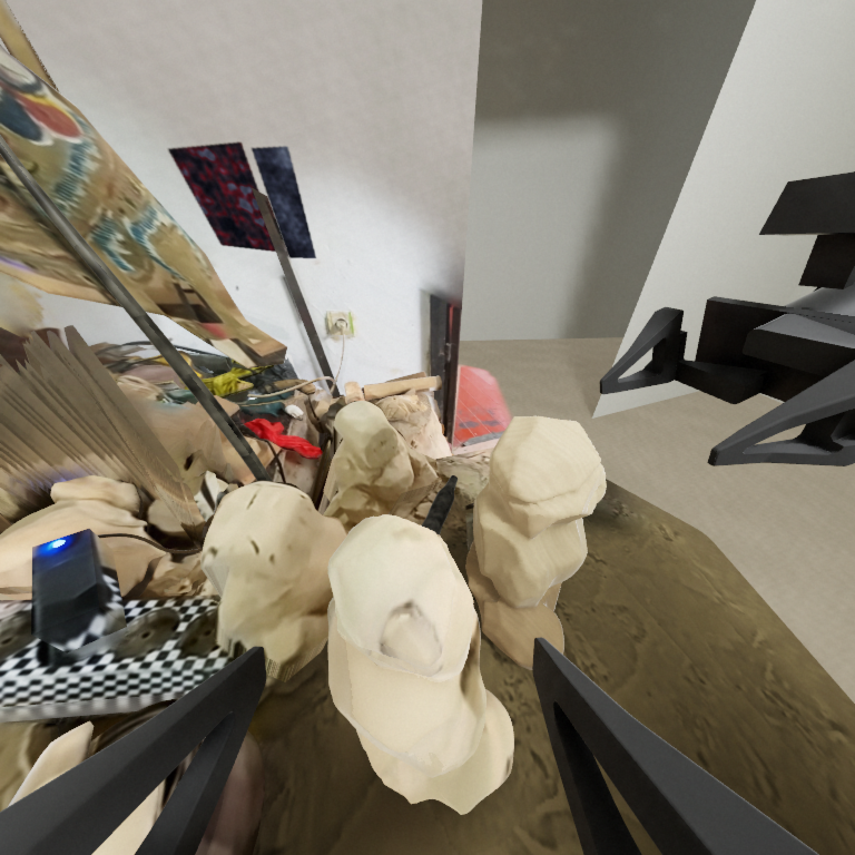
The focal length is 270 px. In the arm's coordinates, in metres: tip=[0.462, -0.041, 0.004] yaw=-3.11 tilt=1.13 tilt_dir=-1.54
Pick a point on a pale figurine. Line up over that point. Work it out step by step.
Pale figurine: at (448, 735)
Spot straight below the gripper: (403, 689)
Error right in the image ≈ 0.019 m
Error up in the image ≈ -0.010 m
Image right, in the arm's axes = (cos(yaw), sin(yaw)) = (cos(-3.11), sin(-3.11)) = (-1.000, -0.032)
Image up, in the arm's axes = (-sin(yaw), cos(yaw)) = (0.032, -1.000)
Move = error right * image right + error up * image up = 0.019 * (-1.000, -0.032) + (-0.010) * (0.032, -1.000) = (-0.019, 0.009) m
Target = tip + move = (0.462, -0.041) + (-0.019, 0.009) = (0.443, -0.032) m
Distance to move = sqrt((-0.019)^2 + 0.009^2) = 0.021 m
Lined up before the move (within 0.02 m)? 0.021 >= 0.02, so no
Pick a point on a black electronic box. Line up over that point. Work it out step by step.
Black electronic box: at (80, 608)
Spot straight below the gripper: (403, 689)
Error right in the image ≈ -0.202 m
Error up in the image ≈ 0.045 m
Image right, in the arm's axes = (cos(yaw), sin(yaw)) = (cos(-3.11), sin(-3.11)) = (-1.000, -0.032)
Image up, in the arm's axes = (-sin(yaw), cos(yaw)) = (0.032, -1.000)
Move = error right * image right + error up * image up = -0.202 * (-1.000, -0.032) + 0.045 * (0.032, -1.000) = (0.203, -0.039) m
Target = tip + move = (0.462, -0.041) + (0.203, -0.039) = (0.665, -0.080) m
Distance to move = sqrt(0.203^2 + (-0.039)^2) = 0.207 m
Lined up before the move (within 0.02 m)? 0.207 >= 0.02, so no
